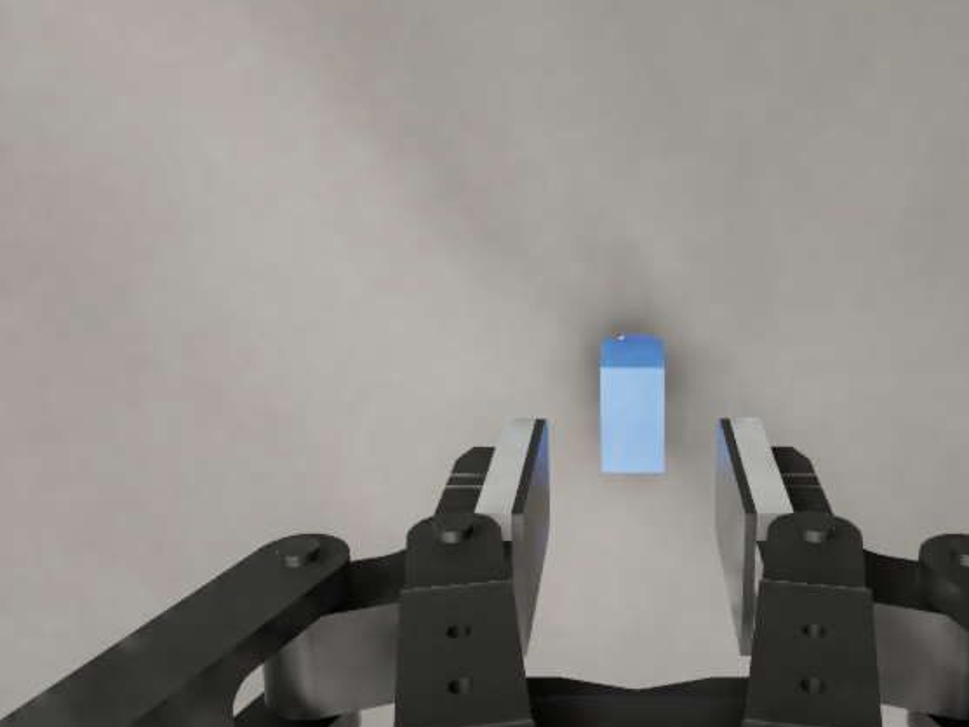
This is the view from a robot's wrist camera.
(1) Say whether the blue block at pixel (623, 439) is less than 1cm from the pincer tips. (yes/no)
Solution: No
